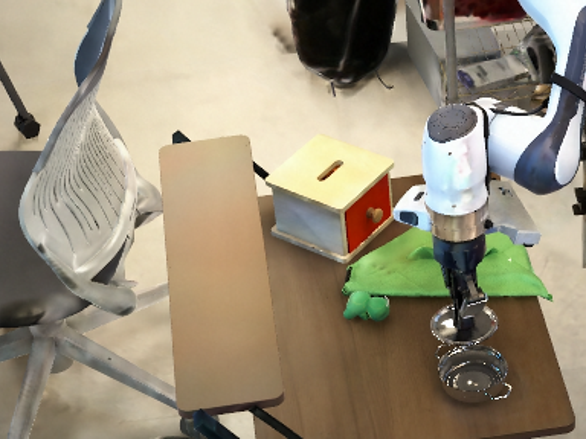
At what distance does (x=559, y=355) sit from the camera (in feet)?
12.652

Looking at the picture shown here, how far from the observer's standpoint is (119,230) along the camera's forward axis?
349.2 centimetres

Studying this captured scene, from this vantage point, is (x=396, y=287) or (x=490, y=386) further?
(x=396, y=287)

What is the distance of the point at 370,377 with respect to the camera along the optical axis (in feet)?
9.203

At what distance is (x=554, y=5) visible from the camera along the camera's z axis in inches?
101.77

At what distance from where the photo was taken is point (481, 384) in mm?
2767

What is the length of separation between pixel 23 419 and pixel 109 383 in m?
0.302

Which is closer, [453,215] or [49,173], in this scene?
[453,215]

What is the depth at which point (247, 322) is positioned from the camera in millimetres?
2733

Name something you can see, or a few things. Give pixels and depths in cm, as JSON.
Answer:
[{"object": "silver pot", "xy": [487, 380], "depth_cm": 277.3}, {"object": "pot lid", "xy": [452, 333], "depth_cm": 277.8}, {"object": "wooden box", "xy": [350, 217], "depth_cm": 298.4}, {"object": "grey office chair", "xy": [60, 232], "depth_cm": 337.4}]

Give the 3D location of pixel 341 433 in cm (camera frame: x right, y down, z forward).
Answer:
(6.8, 30.2, 271.8)

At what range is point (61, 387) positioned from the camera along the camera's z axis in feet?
12.792

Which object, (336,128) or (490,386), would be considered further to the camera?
(336,128)

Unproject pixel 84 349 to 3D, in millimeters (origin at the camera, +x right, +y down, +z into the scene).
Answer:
(-402, 252, 3726)

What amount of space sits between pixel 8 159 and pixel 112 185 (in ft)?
1.093

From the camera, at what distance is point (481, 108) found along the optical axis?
8.578ft

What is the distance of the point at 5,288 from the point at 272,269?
0.654 metres

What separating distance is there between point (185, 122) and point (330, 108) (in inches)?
13.71
